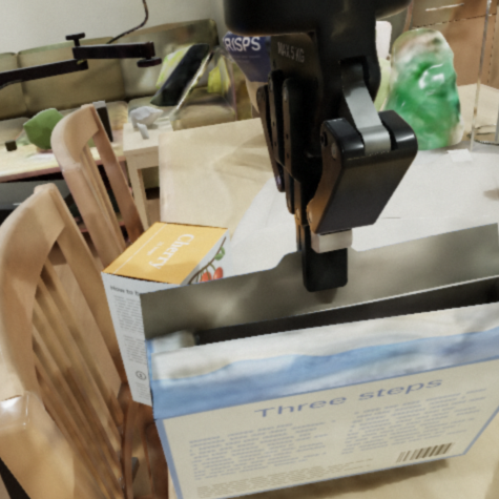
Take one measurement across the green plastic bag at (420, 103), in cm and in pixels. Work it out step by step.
Actual span ≈ 21.3 cm
Endpoints: (410, 30), (428, 150)
Span in the image = sqrt((428 - 410)^2 + (150 - 30)^2) = 121 px
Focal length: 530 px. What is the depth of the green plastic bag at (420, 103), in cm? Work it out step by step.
Distance from the camera = focal length * actual span / span in the image = 530 * 21.3 / 121 = 93.3 cm
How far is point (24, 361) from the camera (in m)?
0.414
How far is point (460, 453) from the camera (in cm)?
34.6
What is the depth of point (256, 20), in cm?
19.6
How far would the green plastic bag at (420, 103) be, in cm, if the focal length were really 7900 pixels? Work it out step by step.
Distance from the camera = focal length * actual span / span in the image = 7900 * 21.3 / 121 = 1390.7 cm
